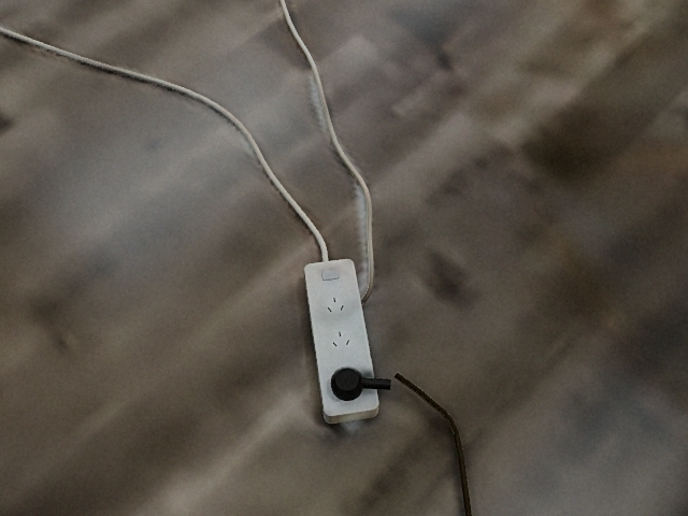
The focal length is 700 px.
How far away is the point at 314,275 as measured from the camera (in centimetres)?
80.2

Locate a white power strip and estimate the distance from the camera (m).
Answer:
(335, 312), 0.779 m

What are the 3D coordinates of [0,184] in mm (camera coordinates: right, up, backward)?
(-432, 93, -900)

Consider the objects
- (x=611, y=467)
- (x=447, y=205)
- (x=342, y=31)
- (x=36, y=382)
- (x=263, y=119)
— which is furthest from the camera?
(x=342, y=31)

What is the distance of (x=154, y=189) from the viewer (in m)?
0.896

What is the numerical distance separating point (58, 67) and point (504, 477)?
80.1 centimetres

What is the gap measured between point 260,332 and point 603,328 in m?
0.394

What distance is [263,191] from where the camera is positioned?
2.935ft

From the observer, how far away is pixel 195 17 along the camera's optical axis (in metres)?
1.048

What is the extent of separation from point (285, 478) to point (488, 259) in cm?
34.8

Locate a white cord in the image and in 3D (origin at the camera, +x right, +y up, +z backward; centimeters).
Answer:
(66, 54), at (-39.1, 28.7, -100.3)

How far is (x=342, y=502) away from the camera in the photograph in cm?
70.8

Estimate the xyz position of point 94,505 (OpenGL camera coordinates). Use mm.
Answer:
(-249, -247, -708)

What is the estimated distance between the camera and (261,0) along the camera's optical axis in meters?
1.067

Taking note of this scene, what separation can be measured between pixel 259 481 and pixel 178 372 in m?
0.151

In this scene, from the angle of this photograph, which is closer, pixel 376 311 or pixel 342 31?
pixel 376 311

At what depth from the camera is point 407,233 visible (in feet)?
2.834

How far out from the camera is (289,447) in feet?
2.413
